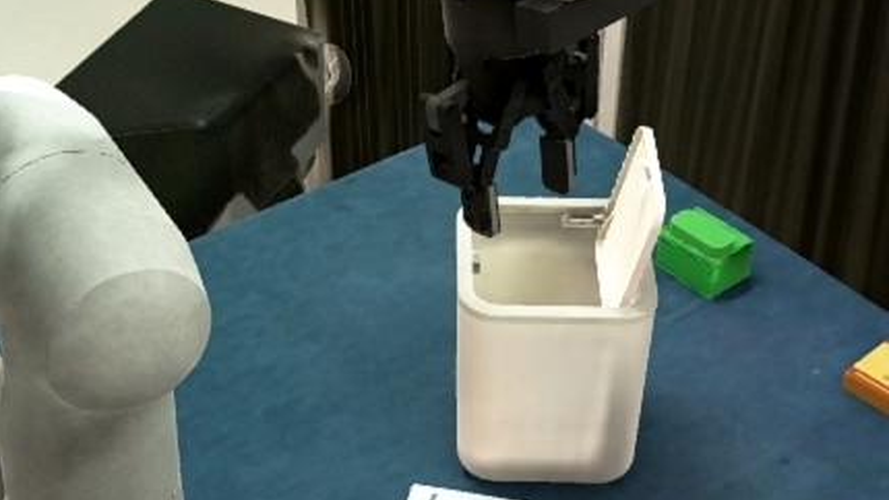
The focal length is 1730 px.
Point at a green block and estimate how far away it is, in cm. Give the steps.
Position in the image: (712, 265)
Edges: (686, 282), (723, 221)
Size in pixels = √((723 − 686)² + (282 − 221)²) = 71 px
Real size ≈ 6.4 cm
Distance = focal length × real size / size in pixels = 1730 × 6.4 / 71 = 155.9 cm
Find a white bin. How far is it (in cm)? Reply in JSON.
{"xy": [584, 271], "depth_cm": 133.0}
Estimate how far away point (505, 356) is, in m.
1.205
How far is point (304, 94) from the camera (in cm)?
197.9
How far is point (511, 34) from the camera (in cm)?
100.0
